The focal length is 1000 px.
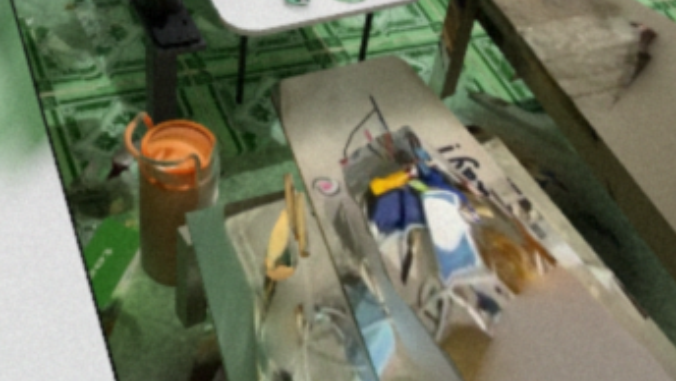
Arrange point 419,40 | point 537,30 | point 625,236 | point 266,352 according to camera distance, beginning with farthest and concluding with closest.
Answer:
point 419,40 > point 625,236 > point 537,30 > point 266,352

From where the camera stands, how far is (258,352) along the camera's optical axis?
128.5 cm

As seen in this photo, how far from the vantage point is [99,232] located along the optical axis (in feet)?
5.432

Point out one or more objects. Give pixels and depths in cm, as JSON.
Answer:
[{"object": "orange water bottle", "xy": [162, 215], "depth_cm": 147.2}]

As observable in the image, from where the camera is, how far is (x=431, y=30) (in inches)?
84.40

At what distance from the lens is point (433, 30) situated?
7.036 ft

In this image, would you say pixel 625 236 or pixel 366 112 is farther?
pixel 625 236

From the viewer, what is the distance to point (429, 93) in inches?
64.88

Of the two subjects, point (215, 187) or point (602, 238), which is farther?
point (602, 238)

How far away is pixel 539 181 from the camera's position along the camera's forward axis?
6.124ft

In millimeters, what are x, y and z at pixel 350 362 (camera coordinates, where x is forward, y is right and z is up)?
(1292, 17, -220)

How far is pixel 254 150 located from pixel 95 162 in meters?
0.278

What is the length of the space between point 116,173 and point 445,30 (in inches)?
26.05

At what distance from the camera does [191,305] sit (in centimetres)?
151.1

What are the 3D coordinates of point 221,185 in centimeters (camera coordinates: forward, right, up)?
(175.9, -20.3, 0.9)

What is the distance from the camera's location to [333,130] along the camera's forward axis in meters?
1.557

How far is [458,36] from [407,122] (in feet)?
1.174

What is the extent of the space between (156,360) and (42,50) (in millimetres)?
740
